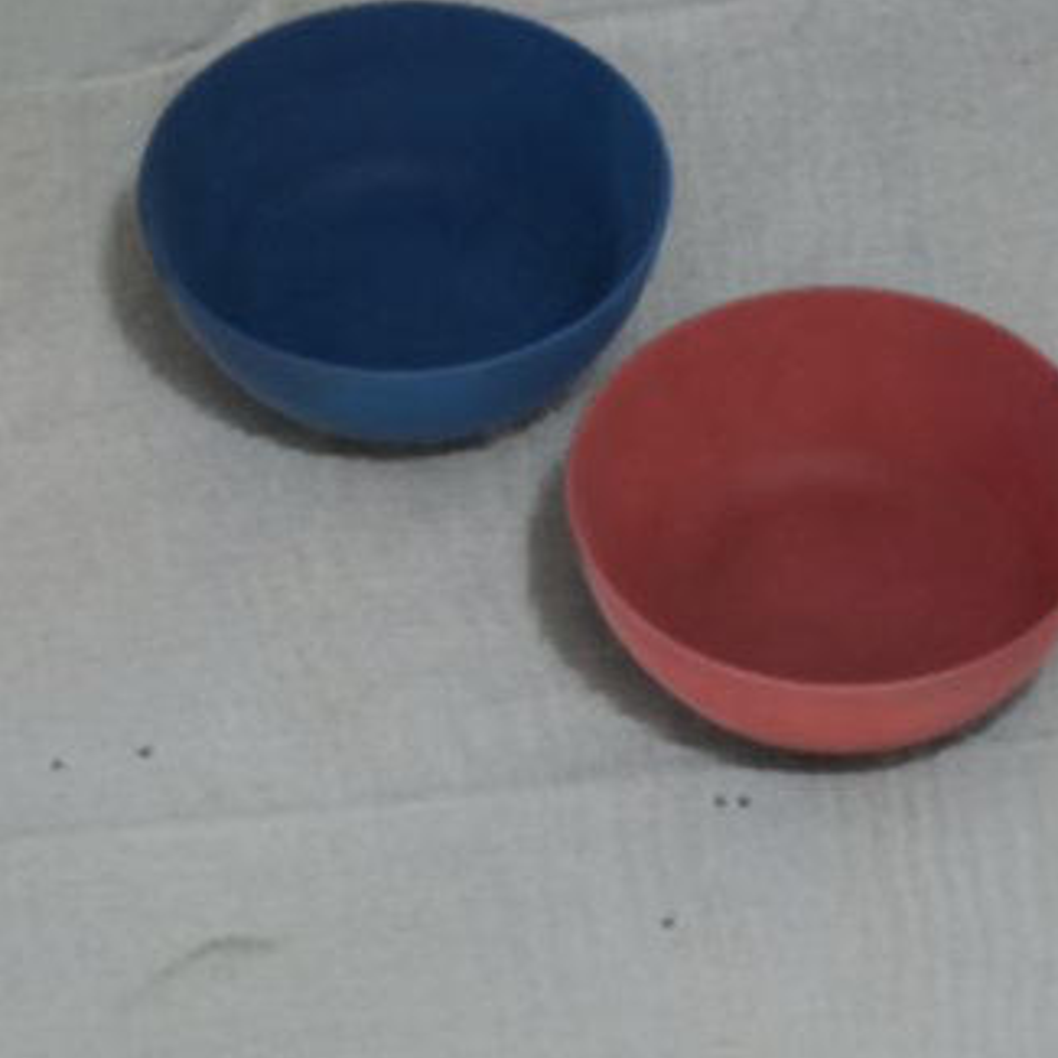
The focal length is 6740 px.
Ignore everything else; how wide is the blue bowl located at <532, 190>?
0.13 m
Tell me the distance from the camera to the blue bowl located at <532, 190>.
1.66 m
